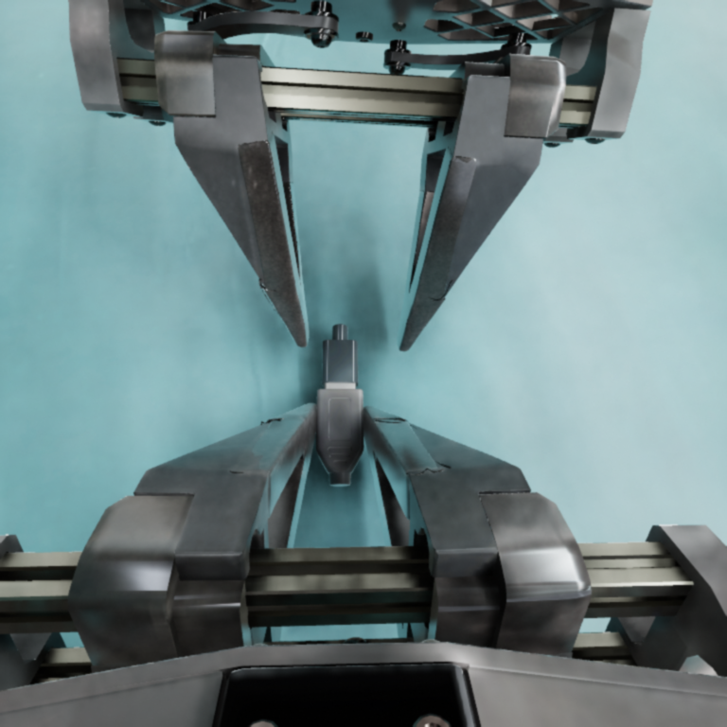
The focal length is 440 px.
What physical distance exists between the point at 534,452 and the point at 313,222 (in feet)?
0.473

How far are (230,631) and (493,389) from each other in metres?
0.139

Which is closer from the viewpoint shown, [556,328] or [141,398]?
[141,398]

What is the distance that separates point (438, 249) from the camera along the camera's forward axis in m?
0.139

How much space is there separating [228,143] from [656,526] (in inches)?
5.36

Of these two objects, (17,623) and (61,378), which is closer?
(17,623)

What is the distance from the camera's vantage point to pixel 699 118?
25.2 cm

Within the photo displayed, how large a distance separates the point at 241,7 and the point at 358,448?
0.144 meters

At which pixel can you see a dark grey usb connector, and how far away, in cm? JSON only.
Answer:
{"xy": [343, 431], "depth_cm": 15.8}

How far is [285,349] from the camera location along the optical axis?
18.7 cm

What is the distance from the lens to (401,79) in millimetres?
119

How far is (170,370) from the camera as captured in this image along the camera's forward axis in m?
0.181

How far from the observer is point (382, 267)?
0.671ft

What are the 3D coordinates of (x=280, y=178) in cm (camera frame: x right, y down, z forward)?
(-2.5, -5.5, 13.0)

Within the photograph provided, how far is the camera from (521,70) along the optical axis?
0.113m

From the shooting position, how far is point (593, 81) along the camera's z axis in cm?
12.4

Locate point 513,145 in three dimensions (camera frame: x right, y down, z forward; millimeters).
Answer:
(41, -59, 119)

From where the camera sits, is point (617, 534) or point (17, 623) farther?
point (617, 534)
